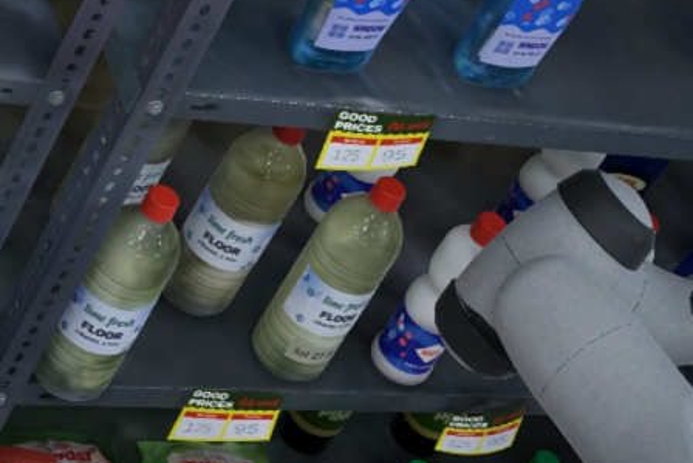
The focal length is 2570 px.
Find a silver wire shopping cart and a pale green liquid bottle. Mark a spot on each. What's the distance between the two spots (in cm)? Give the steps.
Silver wire shopping cart: at (20, 457), depth ≈ 250.3 cm
Pale green liquid bottle: at (291, 319), depth ≈ 248.9 cm
Gap across the image ≈ 29.6 cm
Depth gap = 250.3 − 248.9 = 1.4 cm
Total distance = √(gap across the image² + depth gap²) = √(29.6² + 1.4²) = 29.6 cm
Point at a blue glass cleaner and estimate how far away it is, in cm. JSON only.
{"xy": [546, 8], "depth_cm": 227.4}
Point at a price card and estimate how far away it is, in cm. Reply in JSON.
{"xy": [198, 415], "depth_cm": 249.7}
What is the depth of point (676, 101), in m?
2.455
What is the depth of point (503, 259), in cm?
227.4
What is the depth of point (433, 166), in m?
2.879
